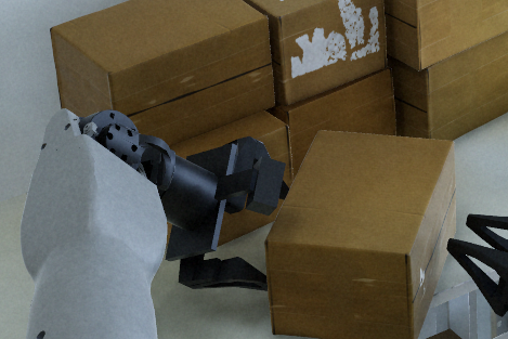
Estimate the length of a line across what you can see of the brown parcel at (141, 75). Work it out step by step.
Physical span ~ 21.5 cm
Edges: (60, 104), (268, 31)
Span in the image = sqrt((268 - 60)**2 + (104 - 31)**2) = 220 px
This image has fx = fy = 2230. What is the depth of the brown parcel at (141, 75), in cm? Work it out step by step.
Depth = focal length * physical span / span in the image = 2230 * 21.5 / 220 = 217.9 cm
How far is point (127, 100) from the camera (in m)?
2.048
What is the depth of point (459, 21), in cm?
219.7
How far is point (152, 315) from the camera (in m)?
1.746
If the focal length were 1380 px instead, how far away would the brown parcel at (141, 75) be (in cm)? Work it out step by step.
Depth = focal length * physical span / span in the image = 1380 * 21.5 / 220 = 134.9 cm
